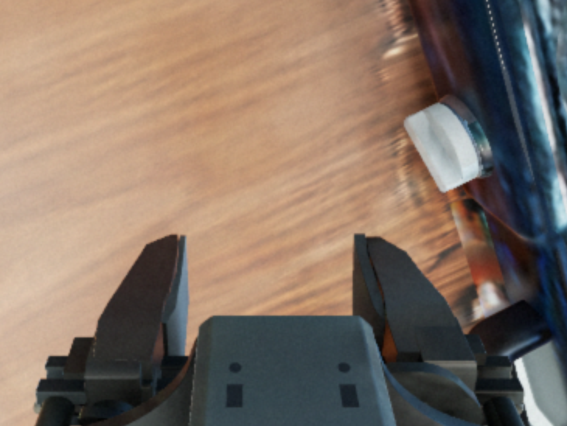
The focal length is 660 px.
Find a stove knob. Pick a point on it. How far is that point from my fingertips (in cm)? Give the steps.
Where the fingertips would meet: pixel (269, 269), depth ≈ 18.0 cm
Stove knob: pixel (448, 159), depth ≈ 21.6 cm
Forward = object depth − fingertip depth = 21.6 − 18.0 = 3.6 cm
Right of the fingertips ≈ 5.9 cm
Down from the fingertips ≈ -2.8 cm
Total distance = √(forward² + right² + down²) = √(3.6² + 5.9² + (-2.8)²) = 7.5 cm
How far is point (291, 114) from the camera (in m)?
0.23
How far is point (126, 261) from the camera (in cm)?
23.0
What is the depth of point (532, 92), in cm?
19.2
